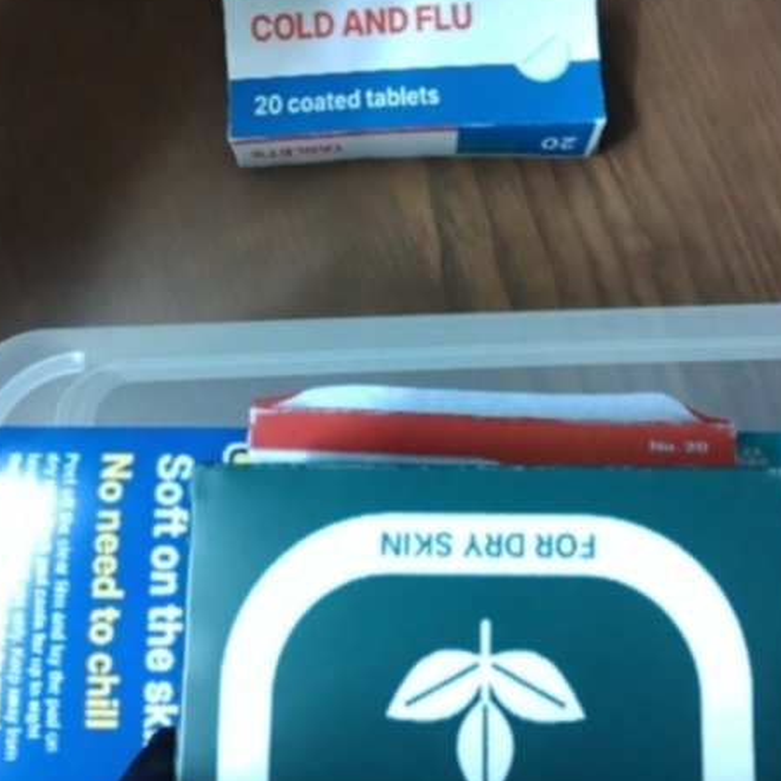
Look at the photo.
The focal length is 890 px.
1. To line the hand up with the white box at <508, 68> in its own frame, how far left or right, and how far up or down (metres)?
Right 0.022 metres; up 0.039 metres.
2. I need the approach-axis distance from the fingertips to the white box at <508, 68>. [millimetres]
221 millimetres.
